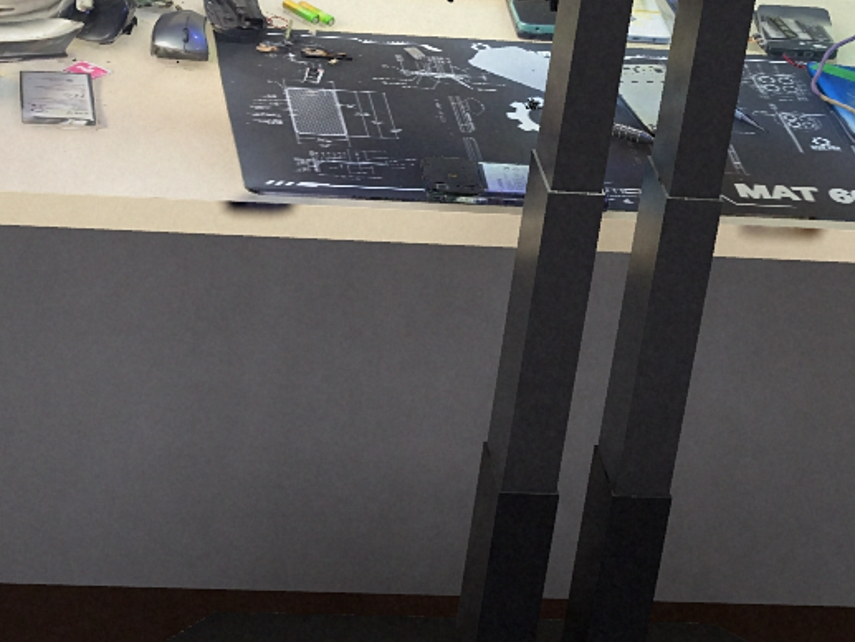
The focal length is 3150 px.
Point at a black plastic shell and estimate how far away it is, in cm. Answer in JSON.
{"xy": [242, 19], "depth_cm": 292.5}
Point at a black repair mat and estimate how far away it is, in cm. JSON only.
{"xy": [369, 138], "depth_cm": 275.8}
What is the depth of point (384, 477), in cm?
339.5
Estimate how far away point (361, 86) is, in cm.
285.4
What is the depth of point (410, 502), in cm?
341.4
